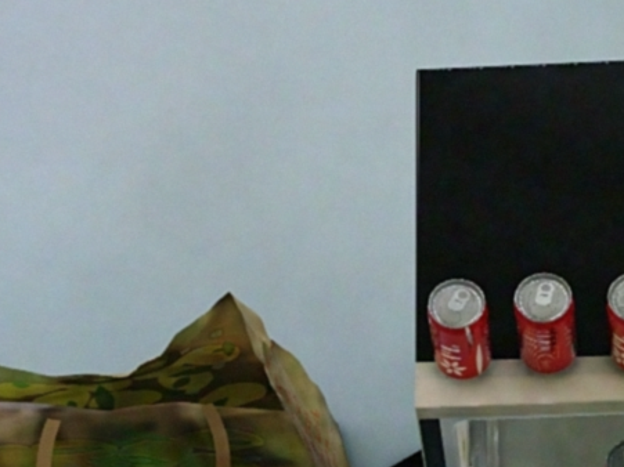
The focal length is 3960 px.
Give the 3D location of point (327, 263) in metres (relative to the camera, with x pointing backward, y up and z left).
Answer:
(-4.815, -0.036, -0.019)

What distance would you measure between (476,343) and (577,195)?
0.234 metres

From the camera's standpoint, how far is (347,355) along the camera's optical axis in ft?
15.559

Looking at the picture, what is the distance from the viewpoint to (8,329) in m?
4.810

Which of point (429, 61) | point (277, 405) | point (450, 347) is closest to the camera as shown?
point (450, 347)

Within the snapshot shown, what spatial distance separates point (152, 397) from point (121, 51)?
59.8 centimetres

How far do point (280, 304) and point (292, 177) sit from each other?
0.183 m

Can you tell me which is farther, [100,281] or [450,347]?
[100,281]

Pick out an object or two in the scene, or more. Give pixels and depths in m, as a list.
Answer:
- red soda can (450, 317): 3.693 m

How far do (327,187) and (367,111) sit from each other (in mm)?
121

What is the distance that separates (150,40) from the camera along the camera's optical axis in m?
5.019

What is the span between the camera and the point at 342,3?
16.470 ft

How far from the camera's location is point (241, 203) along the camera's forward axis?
4.874 meters

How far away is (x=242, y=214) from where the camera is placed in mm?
4865

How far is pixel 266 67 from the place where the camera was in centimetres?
497.9

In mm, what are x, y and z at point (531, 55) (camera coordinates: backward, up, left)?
(-4948, 222, -275)

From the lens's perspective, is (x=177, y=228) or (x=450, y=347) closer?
(x=450, y=347)

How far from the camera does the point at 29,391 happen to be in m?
4.552
